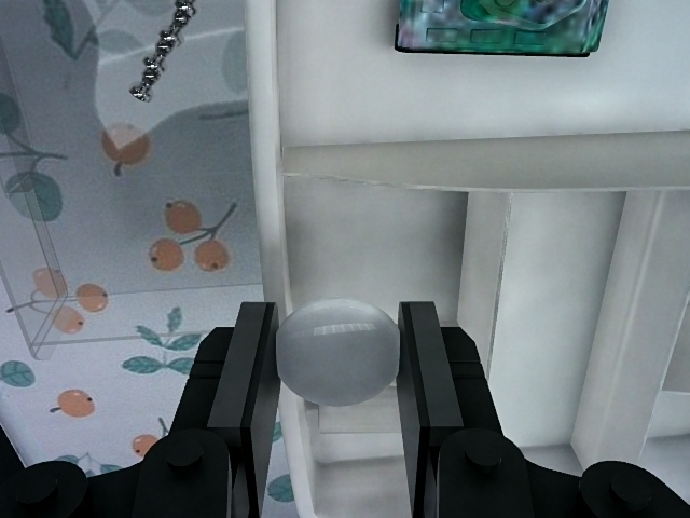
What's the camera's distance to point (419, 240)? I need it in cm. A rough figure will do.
Roughly 18 cm.
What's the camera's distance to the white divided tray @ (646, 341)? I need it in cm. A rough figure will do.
Roughly 17 cm.
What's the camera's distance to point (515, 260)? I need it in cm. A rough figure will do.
Roughly 19 cm.
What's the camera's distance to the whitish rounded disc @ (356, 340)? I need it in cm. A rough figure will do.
Roughly 12 cm.
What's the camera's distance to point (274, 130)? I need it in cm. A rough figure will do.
Roughly 14 cm.
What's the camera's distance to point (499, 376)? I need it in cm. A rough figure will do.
Roughly 21 cm.
